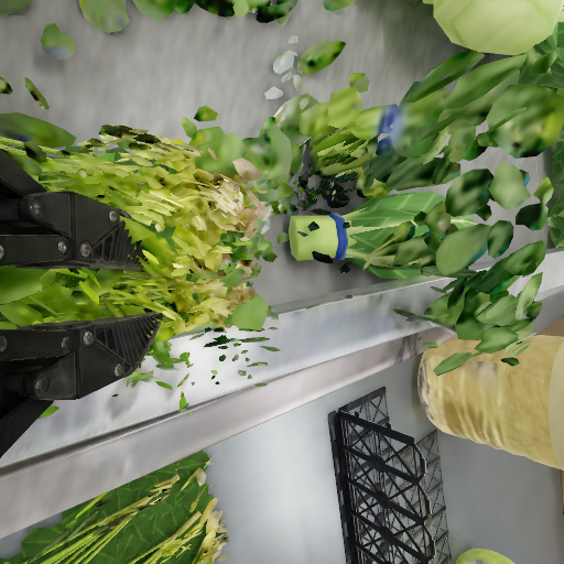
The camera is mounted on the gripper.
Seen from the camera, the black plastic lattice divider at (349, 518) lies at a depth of 46.4cm.
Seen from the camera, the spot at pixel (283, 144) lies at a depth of 25.3cm.
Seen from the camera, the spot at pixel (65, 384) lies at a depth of 11.4cm.
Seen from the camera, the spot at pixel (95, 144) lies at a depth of 16.7cm.
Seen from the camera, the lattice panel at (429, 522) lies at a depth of 56.4cm.
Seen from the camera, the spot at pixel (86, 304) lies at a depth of 15.2cm.
